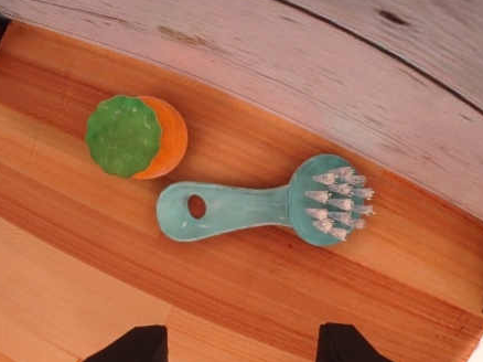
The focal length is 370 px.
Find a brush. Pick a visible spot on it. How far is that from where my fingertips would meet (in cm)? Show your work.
Where the fingertips would meet: pixel (249, 355), depth ≈ 11.9 cm
Brush: pixel (321, 213), depth ≈ 14.1 cm
Forward = object depth - fingertip depth = 14.1 - 11.9 = 2.2 cm
Right of the fingertips ≈ 2.9 cm
Down from the fingertips ≈ -4.8 cm
Distance = √(forward² + right² + down²) = √(2.2² + 2.9² + (-4.8)²) = 6.0 cm
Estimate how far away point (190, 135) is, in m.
0.168
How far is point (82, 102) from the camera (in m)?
0.166
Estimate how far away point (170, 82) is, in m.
0.164
